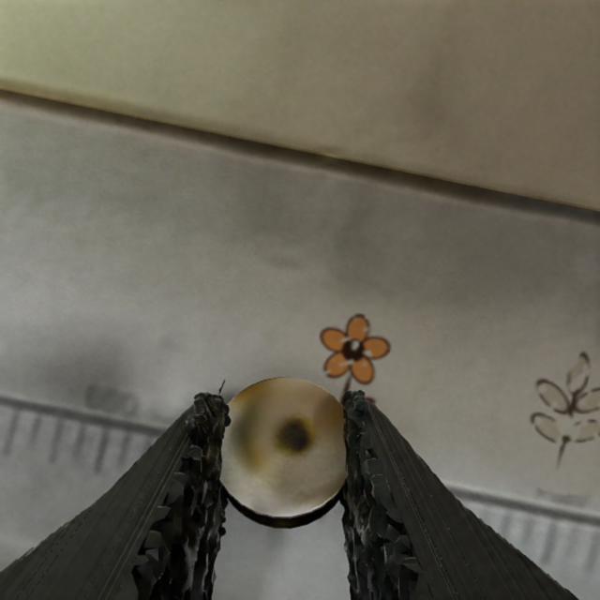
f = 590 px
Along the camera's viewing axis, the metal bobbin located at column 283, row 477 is 9.3 centimeters out.
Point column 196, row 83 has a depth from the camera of 12.9 centimeters.
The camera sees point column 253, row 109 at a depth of 12.9 centimeters.
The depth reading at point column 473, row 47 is 12.8 centimeters.
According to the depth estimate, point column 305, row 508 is 9.1 centimeters from the camera.
